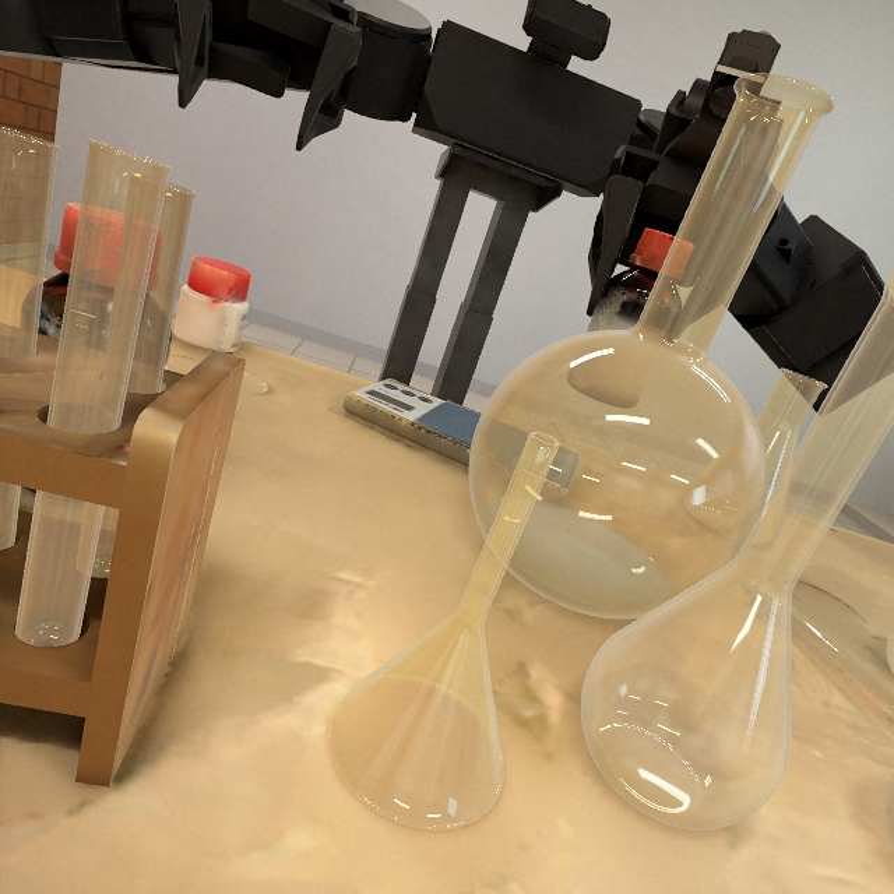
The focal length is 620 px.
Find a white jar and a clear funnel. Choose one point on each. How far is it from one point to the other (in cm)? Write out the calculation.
White jar: pixel (194, 320), depth: about 41.3 cm
Clear funnel: pixel (404, 715), depth: about 15.2 cm
Difference in the image plane: about 21.8 cm
Depth difference = 41.3 - 15.2 = 26.1 cm
Distance = sqrt(difference in the image plane^2 + depth difference^2) = sqrt(21.8^2 + 26.1^2) = 34.0 cm
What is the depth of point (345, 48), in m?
0.395
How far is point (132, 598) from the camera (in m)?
0.117
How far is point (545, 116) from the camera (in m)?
0.757
